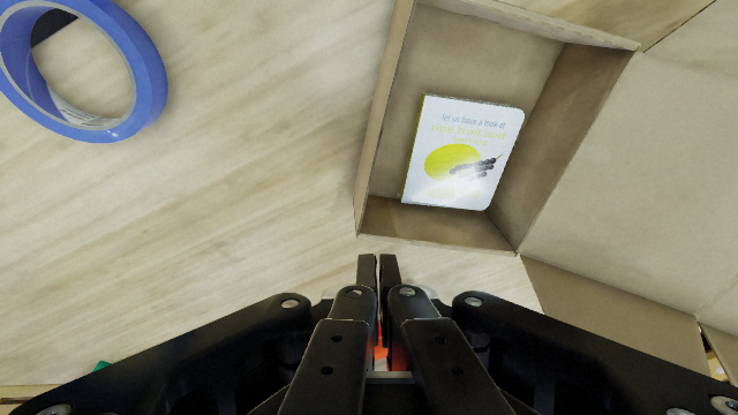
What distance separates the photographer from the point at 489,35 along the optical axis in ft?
0.796

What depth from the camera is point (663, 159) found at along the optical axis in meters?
0.215

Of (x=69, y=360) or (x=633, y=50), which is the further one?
(x=69, y=360)

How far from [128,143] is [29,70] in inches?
2.83

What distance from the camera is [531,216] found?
10.35 inches

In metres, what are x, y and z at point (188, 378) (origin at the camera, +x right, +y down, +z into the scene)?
(-0.037, 0.035, 0.063)

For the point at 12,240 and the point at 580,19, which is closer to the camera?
the point at 580,19

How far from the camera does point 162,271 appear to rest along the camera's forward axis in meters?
0.337

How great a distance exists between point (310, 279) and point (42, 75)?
286 millimetres

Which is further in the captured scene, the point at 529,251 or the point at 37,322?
the point at 37,322

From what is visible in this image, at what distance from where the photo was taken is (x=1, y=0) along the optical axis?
7.44 inches

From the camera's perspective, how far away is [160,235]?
31.3cm

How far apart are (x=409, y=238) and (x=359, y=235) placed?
1.70 inches

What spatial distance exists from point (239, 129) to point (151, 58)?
7.4 centimetres

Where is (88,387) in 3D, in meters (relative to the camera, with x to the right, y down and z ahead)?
(-0.050, 0.032, 0.055)

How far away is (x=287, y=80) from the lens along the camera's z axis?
0.816ft

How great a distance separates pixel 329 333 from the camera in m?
0.065

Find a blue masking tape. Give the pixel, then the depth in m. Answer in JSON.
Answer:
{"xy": [16, 74], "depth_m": 0.214}
